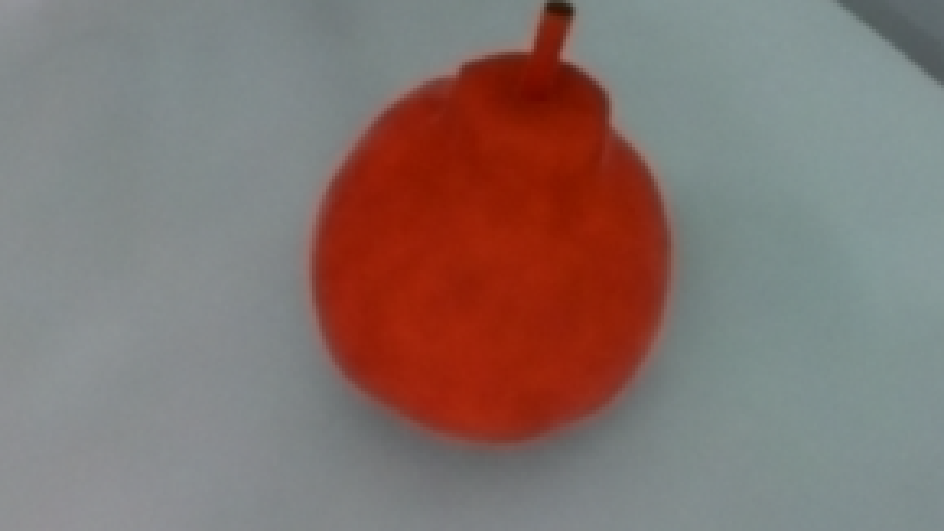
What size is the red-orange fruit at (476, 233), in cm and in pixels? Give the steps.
Physical span ≈ 7.3 cm
Edge pixels: (410, 91), (565, 426)
Apparent span = √((565 − 410)² + (426 − 91)²) = 369 px
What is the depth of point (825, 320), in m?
0.165
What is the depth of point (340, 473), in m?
0.126
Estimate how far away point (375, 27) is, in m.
0.265
